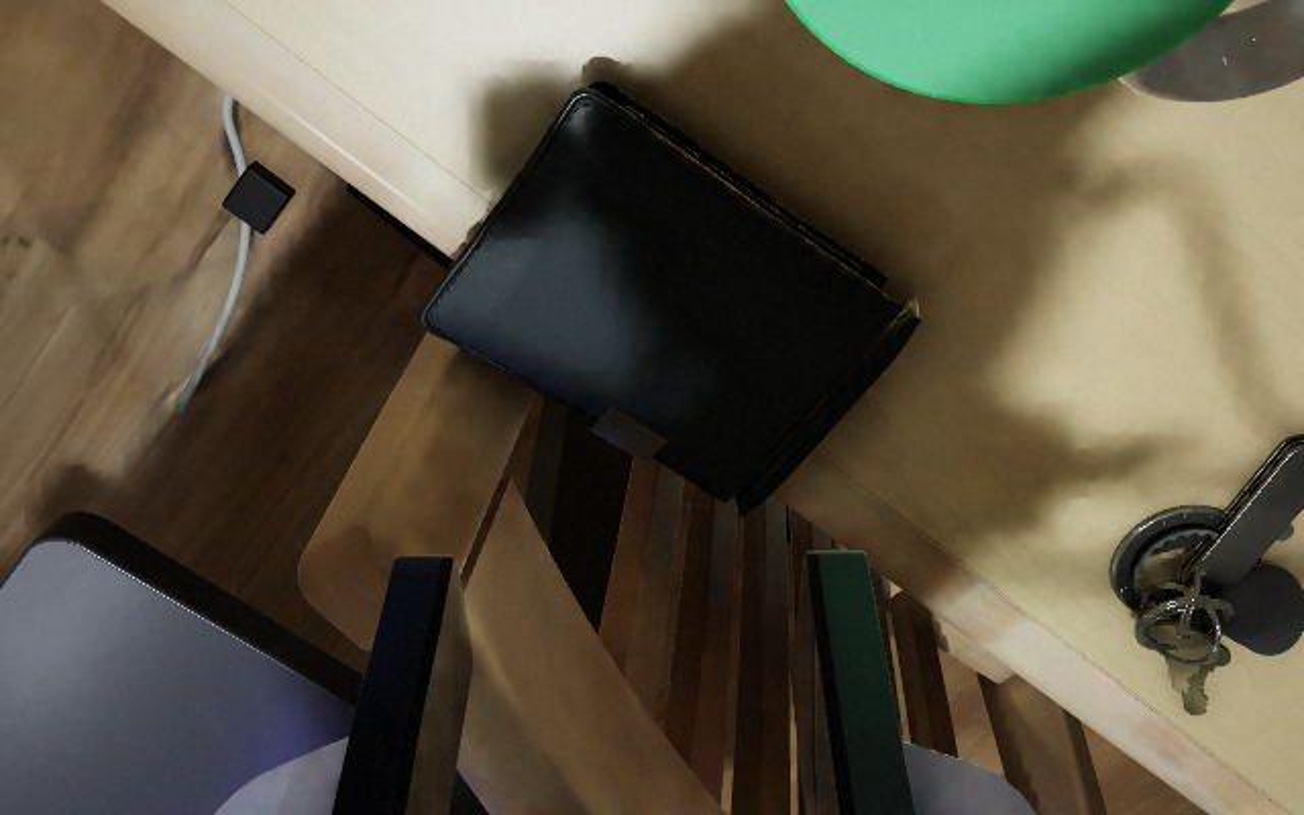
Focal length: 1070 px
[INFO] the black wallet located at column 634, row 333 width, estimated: 11.5 cm
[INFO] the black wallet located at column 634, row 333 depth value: 29.2 cm
